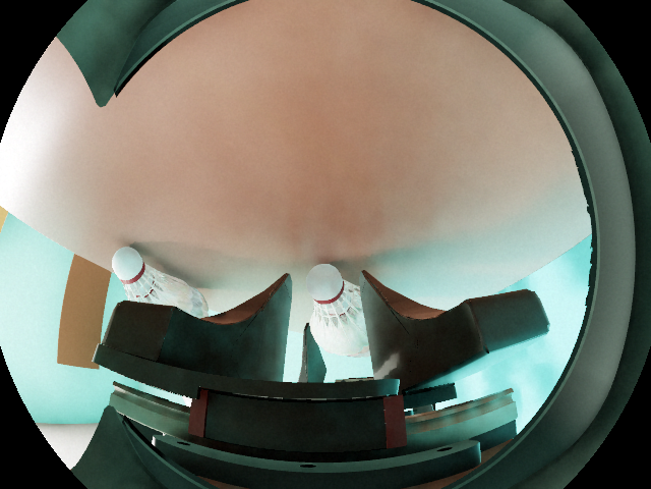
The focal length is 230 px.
(1) what is distance of the shuttlecock located at column 340, row 342 to the camera
[metres] Round it.
Solution: 0.16 metres.
(2) What distance separates the shuttlecock located at column 340, row 342 from the point at column 527, row 92, in metres? Round it.
Solution: 0.17 metres.
(3) Depth of the point at column 527, row 92 from the viewer, in metres? Round it.
Solution: 0.04 metres.
